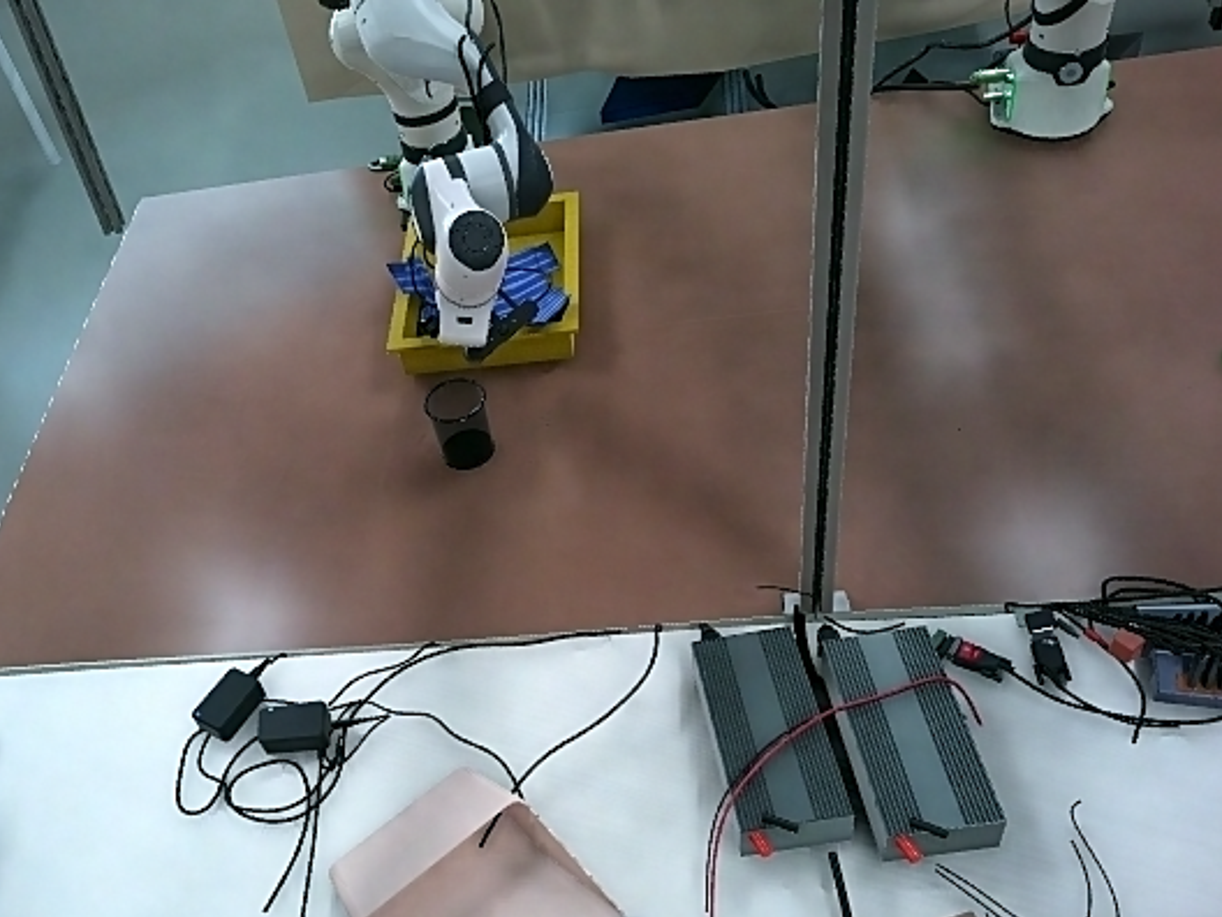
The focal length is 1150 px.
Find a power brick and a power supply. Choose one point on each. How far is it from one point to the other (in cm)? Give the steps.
Power brick: at (230, 693), depth ≈ 144.1 cm
Power supply: at (917, 811), depth ≈ 114.7 cm
Gap across the image ≈ 75.0 cm
Depth gap = 144.1 - 114.7 = 29.4 cm
Distance = √(gap across the image² + depth gap²) = √(75.0² + 29.4²) = 80.6 cm
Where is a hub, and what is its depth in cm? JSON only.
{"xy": [1176, 677], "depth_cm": 121.5}
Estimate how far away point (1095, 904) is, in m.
1.106
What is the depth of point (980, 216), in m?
1.829
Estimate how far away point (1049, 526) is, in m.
1.406
